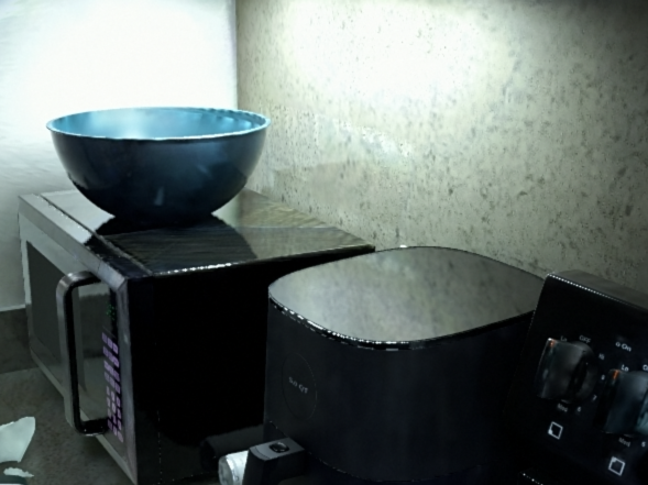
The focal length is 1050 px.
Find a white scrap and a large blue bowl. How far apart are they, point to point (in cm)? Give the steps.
White scrap: pixel (13, 441), depth ≈ 133.9 cm
Large blue bowl: pixel (209, 166), depth ≈ 128.8 cm
Gap across the image ≈ 42.9 cm
Depth gap = 133.9 − 128.8 = 5.1 cm
Distance = √(gap across the image² + depth gap²) = √(42.9² + 5.1²) = 43.2 cm
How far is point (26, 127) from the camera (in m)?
1.546
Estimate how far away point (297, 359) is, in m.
1.012
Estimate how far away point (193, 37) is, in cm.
162.8
